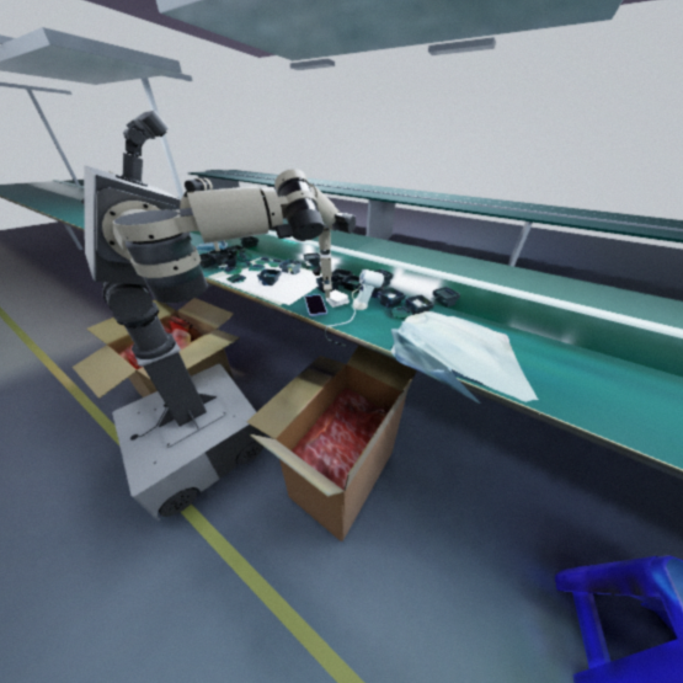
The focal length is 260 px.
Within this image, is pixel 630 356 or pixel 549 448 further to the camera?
pixel 549 448

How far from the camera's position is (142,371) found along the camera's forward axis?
4.267 ft

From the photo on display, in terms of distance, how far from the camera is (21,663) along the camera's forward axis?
36.23 inches

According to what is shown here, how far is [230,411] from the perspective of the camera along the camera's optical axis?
1288 millimetres

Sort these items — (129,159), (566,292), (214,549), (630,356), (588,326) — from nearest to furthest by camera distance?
(129,159), (630,356), (588,326), (214,549), (566,292)

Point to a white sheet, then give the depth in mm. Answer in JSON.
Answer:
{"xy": [289, 289], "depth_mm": 1250}

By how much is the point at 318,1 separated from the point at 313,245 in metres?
1.148

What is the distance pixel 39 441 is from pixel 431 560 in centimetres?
208.2

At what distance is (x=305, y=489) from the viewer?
1.054 metres

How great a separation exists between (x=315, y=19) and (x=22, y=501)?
2.280m

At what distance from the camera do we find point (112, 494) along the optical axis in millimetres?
1294

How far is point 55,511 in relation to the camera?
1.242m

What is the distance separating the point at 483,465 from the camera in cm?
138.5

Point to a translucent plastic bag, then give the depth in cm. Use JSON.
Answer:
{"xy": [476, 350], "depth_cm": 81.7}

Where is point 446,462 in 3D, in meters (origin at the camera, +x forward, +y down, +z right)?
(1.401, 0.637, 0.569)

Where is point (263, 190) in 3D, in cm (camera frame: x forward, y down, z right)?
(52.9, -32.4, -16.2)

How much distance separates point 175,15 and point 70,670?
2109 mm

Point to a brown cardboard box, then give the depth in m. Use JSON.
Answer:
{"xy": [292, 425], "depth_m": 1.038}

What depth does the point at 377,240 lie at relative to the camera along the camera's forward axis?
6.208 feet

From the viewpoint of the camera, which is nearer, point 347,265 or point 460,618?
point 460,618
